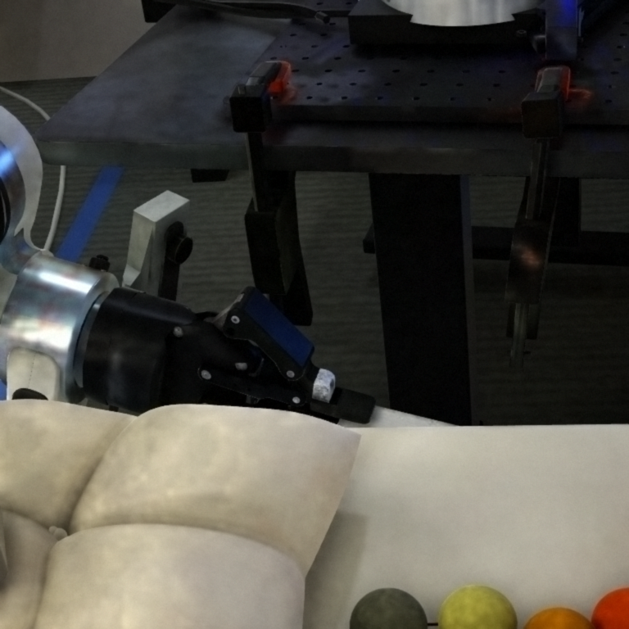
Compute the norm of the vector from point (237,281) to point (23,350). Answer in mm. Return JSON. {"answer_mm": 1428}
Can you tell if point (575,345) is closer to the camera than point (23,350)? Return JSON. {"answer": false}
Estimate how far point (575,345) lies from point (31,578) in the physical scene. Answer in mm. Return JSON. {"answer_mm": 1553}
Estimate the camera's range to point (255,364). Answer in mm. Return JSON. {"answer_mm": 739}
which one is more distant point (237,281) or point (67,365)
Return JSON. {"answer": "point (237,281)"}
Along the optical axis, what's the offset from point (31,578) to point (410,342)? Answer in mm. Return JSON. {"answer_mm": 627}
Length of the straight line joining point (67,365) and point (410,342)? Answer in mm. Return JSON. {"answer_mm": 382}
